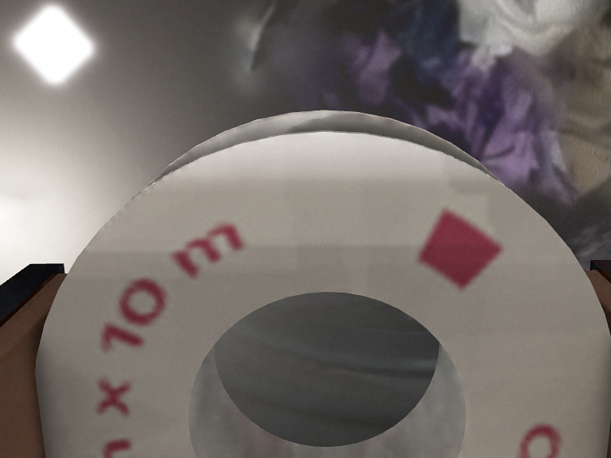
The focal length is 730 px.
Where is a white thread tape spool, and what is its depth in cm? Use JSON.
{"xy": [173, 267], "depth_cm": 6.3}
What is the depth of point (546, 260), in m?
0.063
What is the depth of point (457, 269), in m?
0.063
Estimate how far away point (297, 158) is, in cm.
6.1
